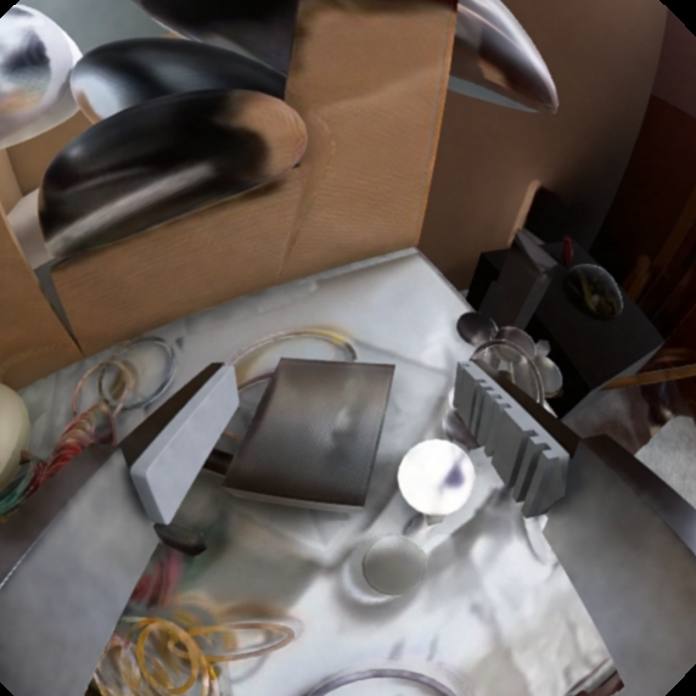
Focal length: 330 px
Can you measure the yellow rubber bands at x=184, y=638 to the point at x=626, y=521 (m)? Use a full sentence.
The straight-line distance between the yellow rubber bands at x=184, y=638 and the point at x=626, y=521 is 0.096 m.
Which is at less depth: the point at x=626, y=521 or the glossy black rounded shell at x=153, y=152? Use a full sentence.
Comparing the point at x=626, y=521 with the glossy black rounded shell at x=153, y=152, the nearer to the camera is the point at x=626, y=521.
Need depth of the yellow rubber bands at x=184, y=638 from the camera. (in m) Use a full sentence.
The camera is separated from the yellow rubber bands at x=184, y=638 by 0.052 m.
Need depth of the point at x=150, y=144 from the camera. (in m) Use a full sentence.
Measured from the camera, the point at x=150, y=144 is 0.064 m away.
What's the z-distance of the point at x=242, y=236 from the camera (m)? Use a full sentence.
Judging by eye, the point at x=242, y=236 is 0.108 m from the camera.
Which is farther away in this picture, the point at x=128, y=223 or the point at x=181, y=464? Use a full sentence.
Between the point at x=181, y=464 and the point at x=128, y=223, the one that lies farther from the camera is the point at x=128, y=223.
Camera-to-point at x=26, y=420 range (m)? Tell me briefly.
The point at x=26, y=420 is at a depth of 0.076 m.
